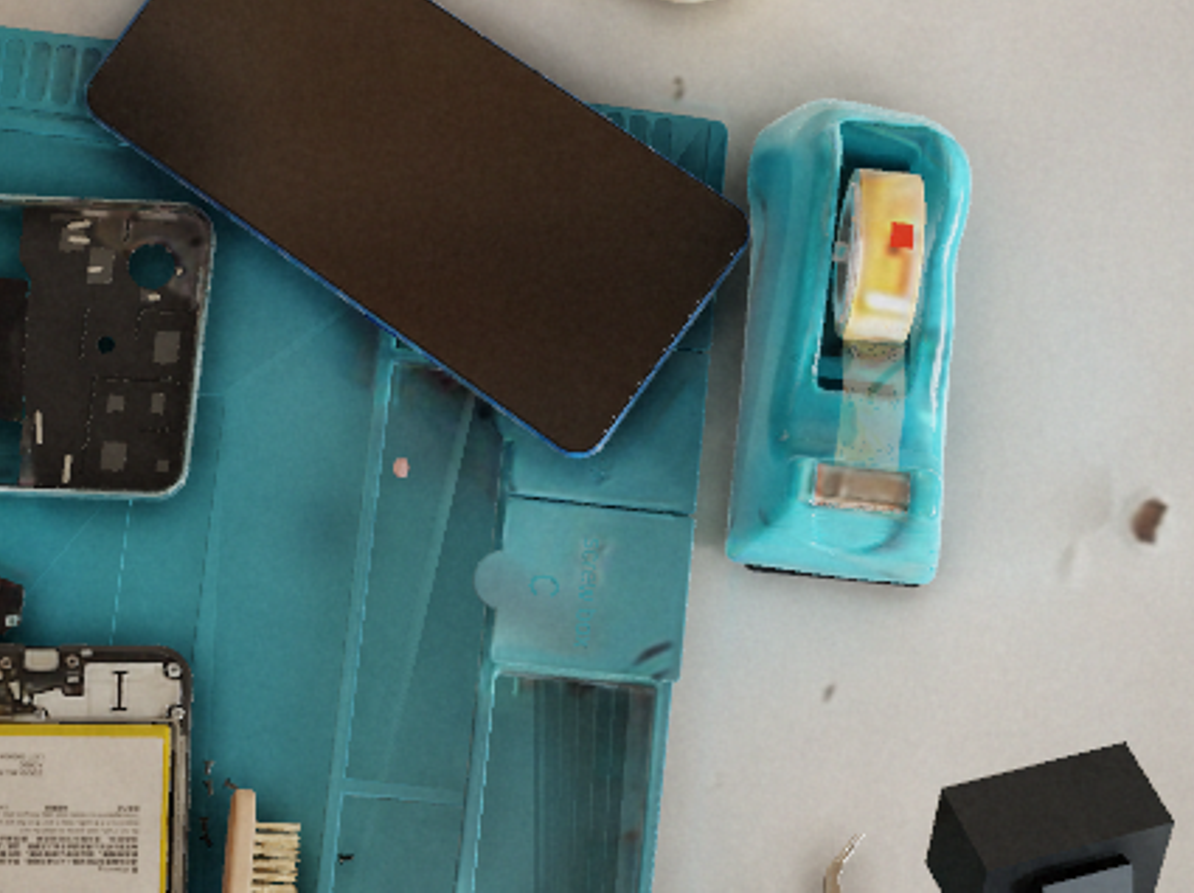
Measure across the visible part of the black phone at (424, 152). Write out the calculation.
True size: about 7.7 cm
Opposite edges: (329, 289), (499, 45)
Apparent size = sqrt((499 - 329)^2 + (289 - 45)^2) = 297 px
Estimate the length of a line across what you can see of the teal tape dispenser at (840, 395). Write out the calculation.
True size: about 12.0 cm
Opposite edges: (825, 578), (866, 104)
Apparent size = sqrt((866 - 825)^2 + (578 - 104)^2) = 476 px
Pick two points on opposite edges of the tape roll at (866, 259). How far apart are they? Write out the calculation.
True size: about 3.7 cm
Opposite edges: (877, 172), (877, 322)
Apparent size = 322 - 172 = 150 px
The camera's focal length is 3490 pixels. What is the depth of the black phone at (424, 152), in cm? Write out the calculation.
Depth = focal length * true size / apparent size = 3490 * 7.7 / 297 = 90.5 cm
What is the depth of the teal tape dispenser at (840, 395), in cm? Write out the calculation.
Depth = focal length * true size / apparent size = 3490 * 12.0 / 476 = 88.0 cm
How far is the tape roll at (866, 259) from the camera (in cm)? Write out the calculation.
Depth = focal length * true size / apparent size = 3490 * 3.7 / 150 = 86.1 cm
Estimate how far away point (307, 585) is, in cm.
87.8
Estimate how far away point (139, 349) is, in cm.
88.5
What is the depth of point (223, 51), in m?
0.898
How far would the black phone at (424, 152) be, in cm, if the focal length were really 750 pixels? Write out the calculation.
Depth = focal length * true size / apparent size = 750 * 7.7 / 297 = 19.4 cm
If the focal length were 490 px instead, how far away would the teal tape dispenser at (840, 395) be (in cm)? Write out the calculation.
Depth = focal length * true size / apparent size = 490 * 12.0 / 476 = 12.4 cm
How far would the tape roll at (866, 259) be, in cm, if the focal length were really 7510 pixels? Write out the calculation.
Depth = focal length * true size / apparent size = 7510 * 3.7 / 150 = 185.2 cm
